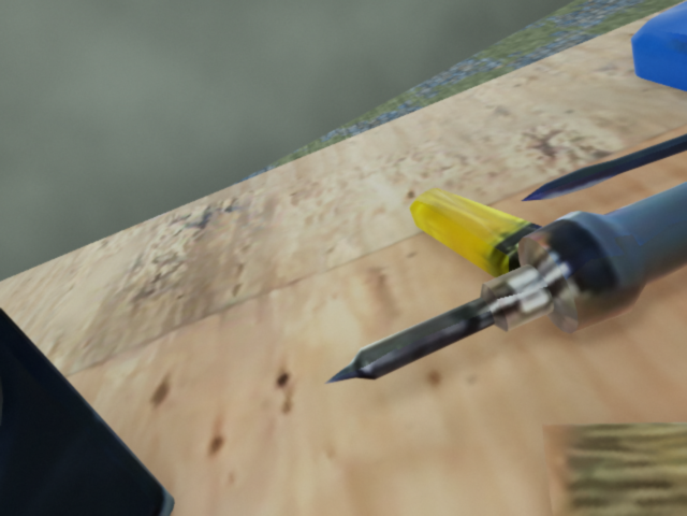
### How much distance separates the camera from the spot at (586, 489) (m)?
0.098 m

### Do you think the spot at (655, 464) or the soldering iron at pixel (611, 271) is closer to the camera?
the spot at (655, 464)

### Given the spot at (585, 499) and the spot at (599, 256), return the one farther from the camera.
the spot at (599, 256)

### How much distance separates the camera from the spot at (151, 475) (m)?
0.143 m

